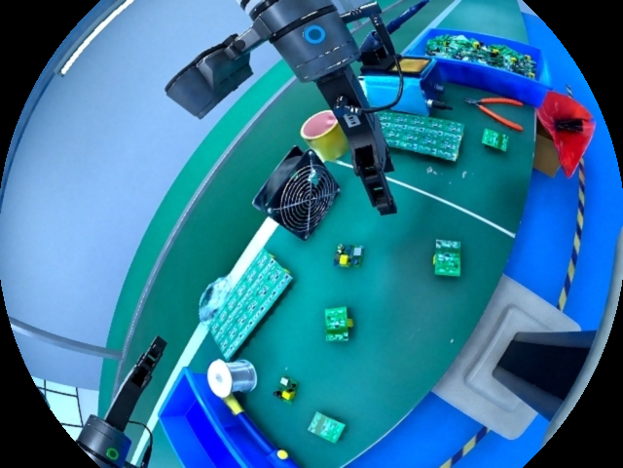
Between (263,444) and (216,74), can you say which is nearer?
(216,74)

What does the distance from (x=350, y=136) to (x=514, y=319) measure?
766 mm

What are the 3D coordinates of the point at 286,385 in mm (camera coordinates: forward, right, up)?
(287, -40, -242)

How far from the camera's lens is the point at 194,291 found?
528 millimetres

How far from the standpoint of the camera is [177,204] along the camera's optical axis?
79.8 centimetres

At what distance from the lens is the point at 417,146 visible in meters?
0.329

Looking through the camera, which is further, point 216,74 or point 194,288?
point 194,288

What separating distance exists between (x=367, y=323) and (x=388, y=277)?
7.2 centimetres

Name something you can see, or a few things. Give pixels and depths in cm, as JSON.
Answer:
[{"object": "blue soldering iron", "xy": [389, 27], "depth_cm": 24.3}, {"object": "circuit board", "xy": [344, 258], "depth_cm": 32.0}, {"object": "black fan", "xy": [278, 202], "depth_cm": 30.7}, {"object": "blue desoldering pump", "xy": [278, 457], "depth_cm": 21.2}]

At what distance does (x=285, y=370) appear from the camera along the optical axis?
30.9cm

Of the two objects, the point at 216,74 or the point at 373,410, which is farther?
the point at 373,410

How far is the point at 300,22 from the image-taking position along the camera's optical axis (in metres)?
0.090

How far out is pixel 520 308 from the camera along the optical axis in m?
0.463

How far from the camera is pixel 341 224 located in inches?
14.46

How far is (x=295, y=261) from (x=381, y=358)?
0.217 meters

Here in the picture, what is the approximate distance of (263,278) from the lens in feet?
1.252

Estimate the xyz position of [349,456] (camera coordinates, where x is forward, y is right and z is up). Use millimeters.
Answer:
(197, 57, -331)

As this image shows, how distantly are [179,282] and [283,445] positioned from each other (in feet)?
1.784
